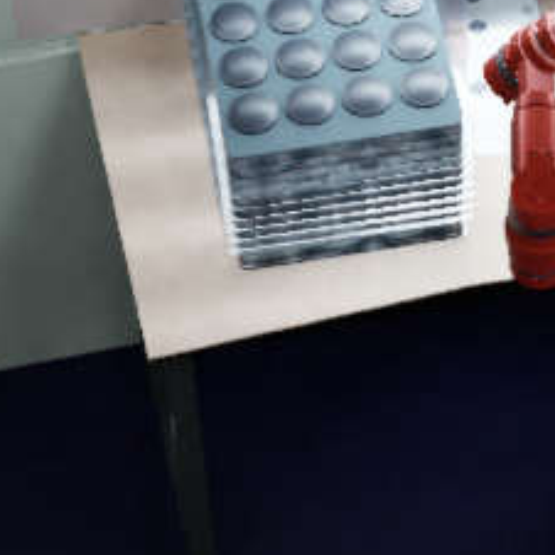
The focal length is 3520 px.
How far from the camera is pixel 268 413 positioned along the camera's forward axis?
5366 mm

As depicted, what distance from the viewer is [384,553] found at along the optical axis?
17.079 feet

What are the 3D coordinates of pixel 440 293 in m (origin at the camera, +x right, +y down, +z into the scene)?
(0.212, 0.021, 4.574)

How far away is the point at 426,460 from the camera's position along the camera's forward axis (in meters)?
5.301

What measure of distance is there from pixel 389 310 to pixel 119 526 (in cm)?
83.8

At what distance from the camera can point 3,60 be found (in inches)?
192.23

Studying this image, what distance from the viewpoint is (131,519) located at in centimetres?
526.4

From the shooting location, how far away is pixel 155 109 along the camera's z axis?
479.0 cm

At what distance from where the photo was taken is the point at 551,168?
406.4 cm

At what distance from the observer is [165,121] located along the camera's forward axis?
188.06 inches

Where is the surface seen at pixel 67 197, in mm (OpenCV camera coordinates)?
(-306, -116, 5137)

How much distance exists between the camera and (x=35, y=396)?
5407 mm

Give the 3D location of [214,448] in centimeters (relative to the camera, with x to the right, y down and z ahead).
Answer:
(-9.5, 25.8, 533.3)
